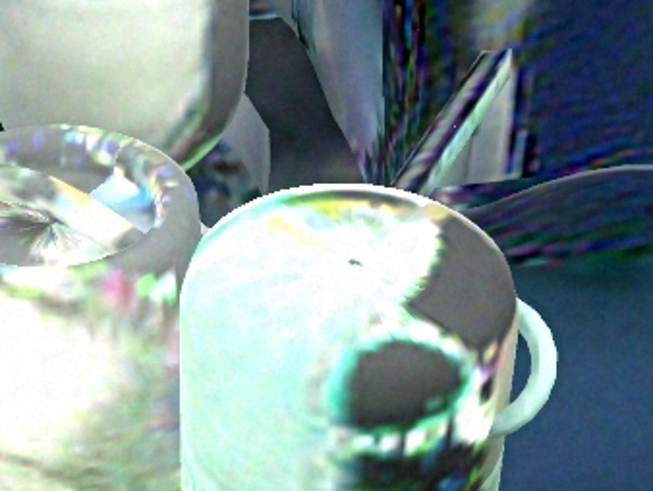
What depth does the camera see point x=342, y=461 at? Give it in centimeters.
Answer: 45.2 centimeters.
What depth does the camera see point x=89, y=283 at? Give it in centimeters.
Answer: 51.0 centimeters.
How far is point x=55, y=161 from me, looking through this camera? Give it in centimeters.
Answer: 56.2 centimeters.
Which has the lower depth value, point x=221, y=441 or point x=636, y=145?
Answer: Point x=221, y=441.
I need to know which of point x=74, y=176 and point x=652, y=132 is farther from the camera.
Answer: Point x=652, y=132.
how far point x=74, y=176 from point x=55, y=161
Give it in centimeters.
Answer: 0.8 centimeters.
